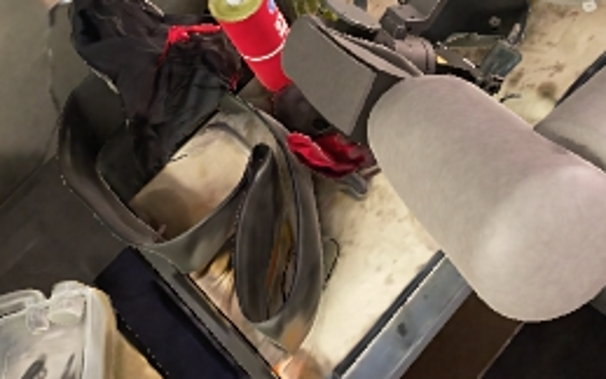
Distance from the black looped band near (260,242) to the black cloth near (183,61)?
30.3 cm
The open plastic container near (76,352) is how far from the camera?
98.4 cm
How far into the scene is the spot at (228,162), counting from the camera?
104.9 cm
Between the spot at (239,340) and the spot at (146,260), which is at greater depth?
the spot at (146,260)
